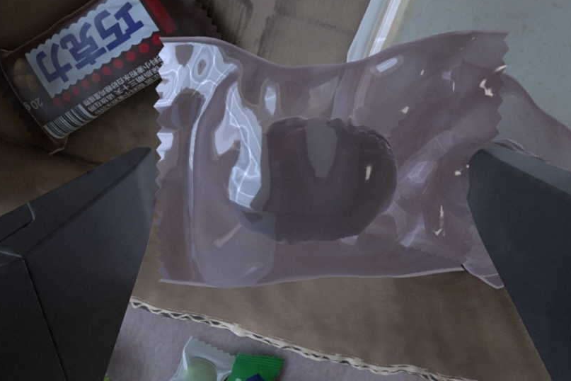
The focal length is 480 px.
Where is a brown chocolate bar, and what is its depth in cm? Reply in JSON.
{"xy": [80, 61], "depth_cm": 15.8}
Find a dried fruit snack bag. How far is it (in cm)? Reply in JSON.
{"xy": [306, 137], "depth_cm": 8.5}
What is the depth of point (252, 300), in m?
0.161
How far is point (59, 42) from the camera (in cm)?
15.6
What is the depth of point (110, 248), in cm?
8.3
